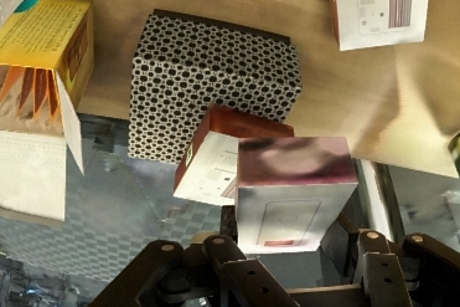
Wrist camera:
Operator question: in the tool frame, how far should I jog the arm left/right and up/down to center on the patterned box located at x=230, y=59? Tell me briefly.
You'd move 2.3 centimetres left and 8.3 centimetres up.
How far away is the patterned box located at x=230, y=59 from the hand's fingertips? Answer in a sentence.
The straight-line distance between the gripper tips and the patterned box located at x=230, y=59 is 10.9 centimetres.
